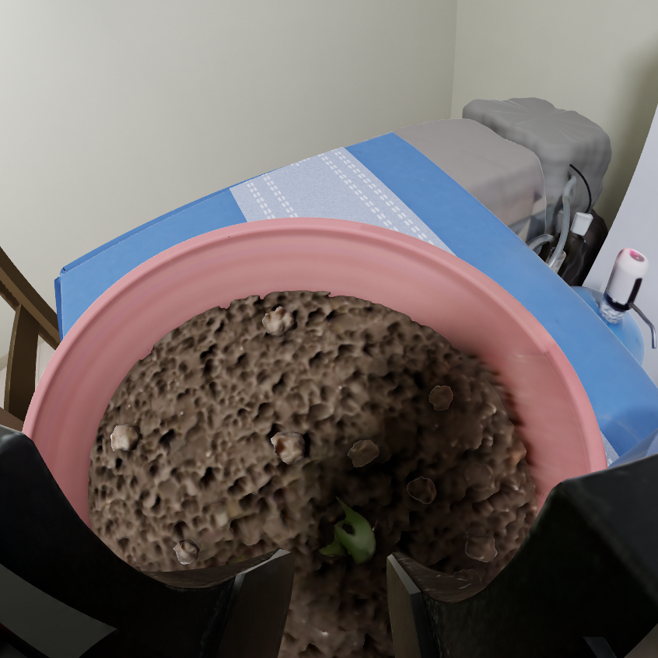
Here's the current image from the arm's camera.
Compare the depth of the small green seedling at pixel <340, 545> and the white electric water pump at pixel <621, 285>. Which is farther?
the white electric water pump
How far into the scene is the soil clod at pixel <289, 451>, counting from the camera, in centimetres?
17.8 cm
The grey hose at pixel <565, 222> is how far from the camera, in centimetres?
58.6 cm
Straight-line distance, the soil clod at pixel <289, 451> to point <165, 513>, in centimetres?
8.7 cm
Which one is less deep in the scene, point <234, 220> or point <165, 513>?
point <165, 513>
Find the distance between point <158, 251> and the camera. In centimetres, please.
38.0 cm
